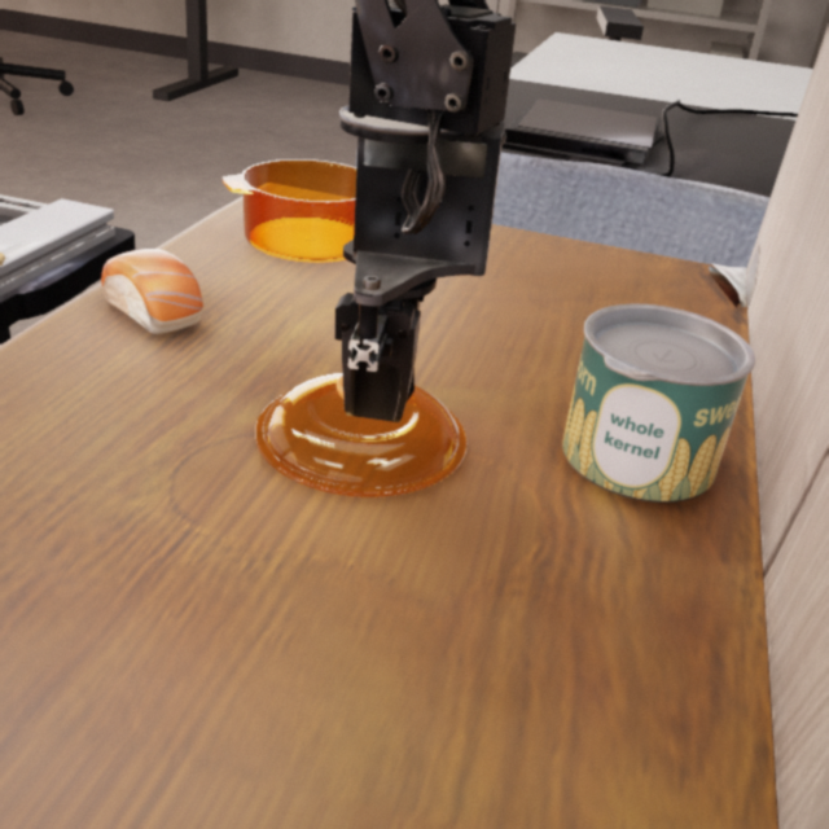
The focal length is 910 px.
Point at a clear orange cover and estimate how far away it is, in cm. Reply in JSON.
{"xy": [386, 457], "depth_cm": 34.7}
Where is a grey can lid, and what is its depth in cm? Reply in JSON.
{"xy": [645, 333], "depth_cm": 38.0}
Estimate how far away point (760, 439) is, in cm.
40.0
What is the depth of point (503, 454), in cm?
38.3
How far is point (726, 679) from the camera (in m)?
0.285
